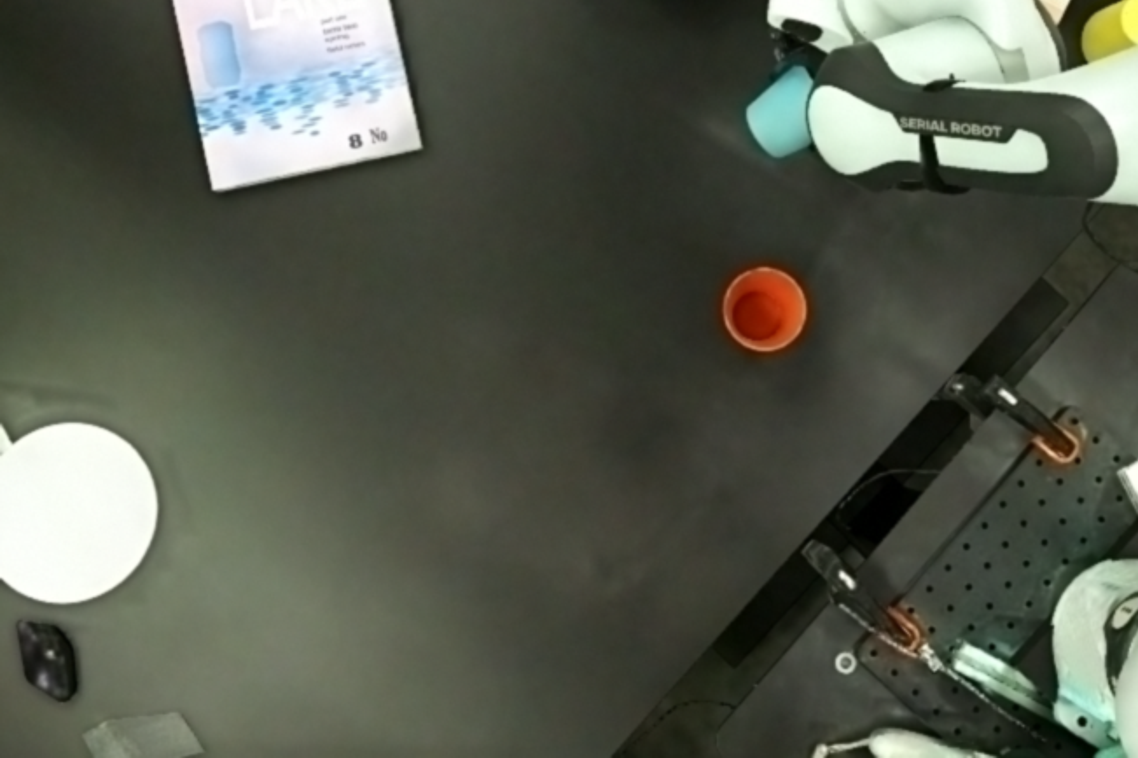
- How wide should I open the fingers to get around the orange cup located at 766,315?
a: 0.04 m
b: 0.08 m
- b
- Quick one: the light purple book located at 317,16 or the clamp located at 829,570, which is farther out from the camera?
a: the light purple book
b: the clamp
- a
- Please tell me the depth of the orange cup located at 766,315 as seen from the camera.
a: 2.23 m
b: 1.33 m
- b
